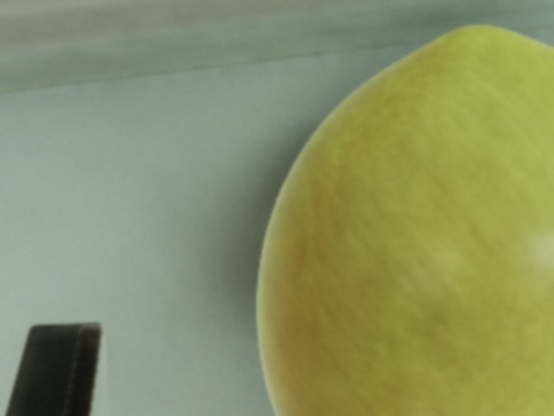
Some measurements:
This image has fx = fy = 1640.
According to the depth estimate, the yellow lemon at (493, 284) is 17.1 centimeters from the camera.
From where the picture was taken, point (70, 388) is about 14.0 centimeters away.
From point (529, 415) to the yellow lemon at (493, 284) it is 1.4 centimeters.
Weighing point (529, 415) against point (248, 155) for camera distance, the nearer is point (529, 415).
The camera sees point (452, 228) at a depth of 17.3 centimeters.
